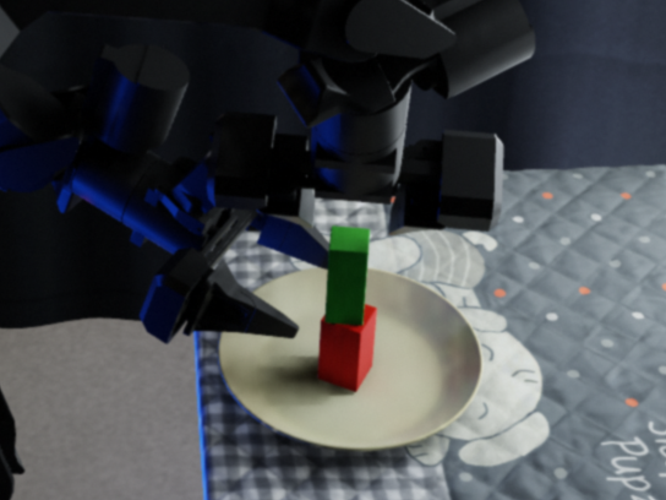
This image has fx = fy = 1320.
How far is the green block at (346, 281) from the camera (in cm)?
98.3
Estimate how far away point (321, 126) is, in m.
0.769
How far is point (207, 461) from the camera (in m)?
0.923
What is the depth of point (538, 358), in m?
1.015
